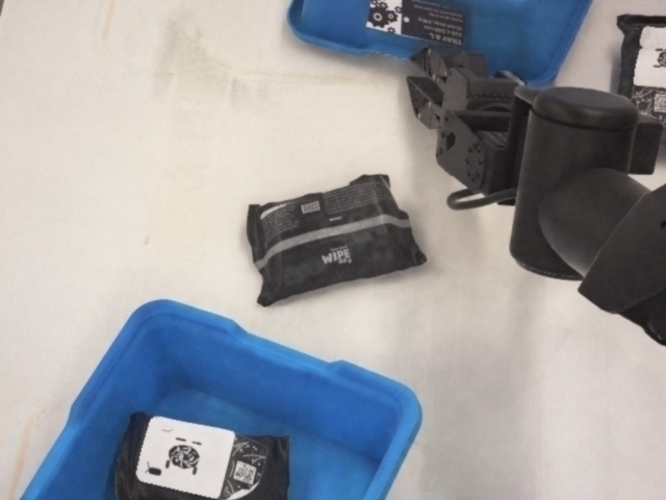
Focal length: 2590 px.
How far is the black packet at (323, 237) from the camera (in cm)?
204.6
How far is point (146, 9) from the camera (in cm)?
222.5
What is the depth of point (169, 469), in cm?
189.6
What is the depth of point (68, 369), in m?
2.011
